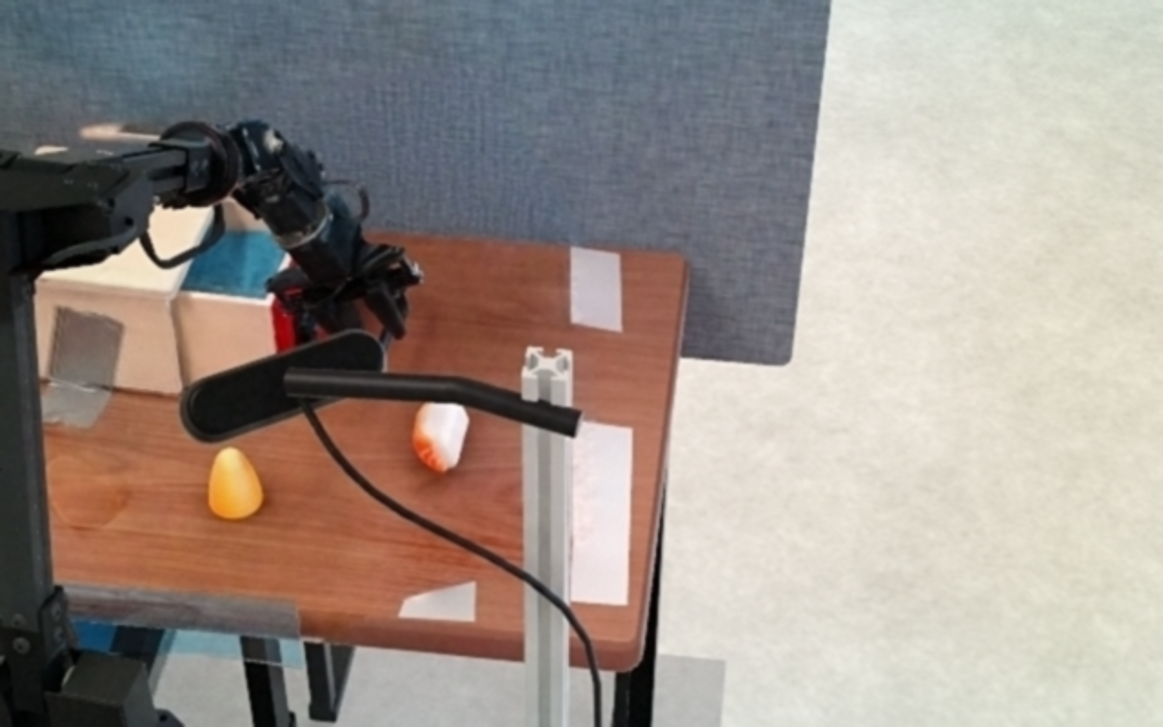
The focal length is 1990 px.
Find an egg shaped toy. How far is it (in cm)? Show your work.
Location: (229, 468)
Edges: (209, 483), (259, 483)
Size in pixels = 259 - 209 = 50 px
True size ~ 3.2 cm
Depth = focal length * true size / size in pixels = 1990 * 3.2 / 50 = 127.4 cm
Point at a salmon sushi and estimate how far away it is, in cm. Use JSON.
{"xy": [451, 422], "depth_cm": 132.6}
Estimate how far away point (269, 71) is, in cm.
144.8
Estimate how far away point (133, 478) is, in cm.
132.3
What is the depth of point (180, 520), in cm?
129.6
